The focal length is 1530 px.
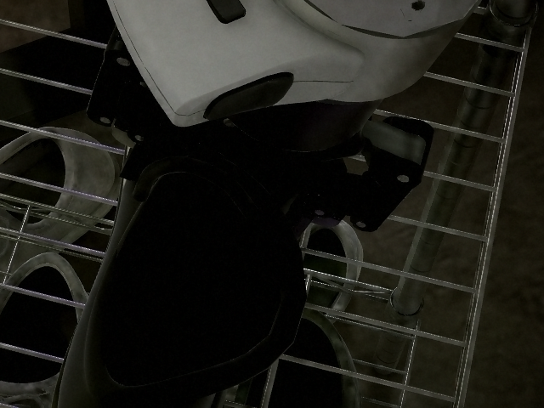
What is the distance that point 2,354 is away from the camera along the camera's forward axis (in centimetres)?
116.5

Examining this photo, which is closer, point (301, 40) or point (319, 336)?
point (301, 40)

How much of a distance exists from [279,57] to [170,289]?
0.741ft

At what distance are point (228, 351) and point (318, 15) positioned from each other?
225mm

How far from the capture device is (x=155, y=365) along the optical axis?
69.4 cm

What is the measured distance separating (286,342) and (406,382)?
56.7 cm

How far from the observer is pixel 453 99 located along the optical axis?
1.506 m

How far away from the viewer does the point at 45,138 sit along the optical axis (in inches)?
54.59

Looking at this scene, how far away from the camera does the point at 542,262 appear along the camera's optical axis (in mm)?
1434

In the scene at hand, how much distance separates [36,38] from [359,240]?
1.262 feet

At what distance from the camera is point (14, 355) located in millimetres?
1177

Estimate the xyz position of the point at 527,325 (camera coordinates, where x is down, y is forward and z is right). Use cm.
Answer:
(11.1, 140.6, 23.4)

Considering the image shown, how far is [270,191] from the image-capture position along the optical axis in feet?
2.254

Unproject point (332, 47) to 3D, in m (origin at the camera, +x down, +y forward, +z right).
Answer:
(-0.052, 0.512, 0.020)

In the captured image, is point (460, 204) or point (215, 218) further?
point (460, 204)

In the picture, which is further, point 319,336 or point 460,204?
point 460,204

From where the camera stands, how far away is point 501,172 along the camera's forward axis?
0.819 metres
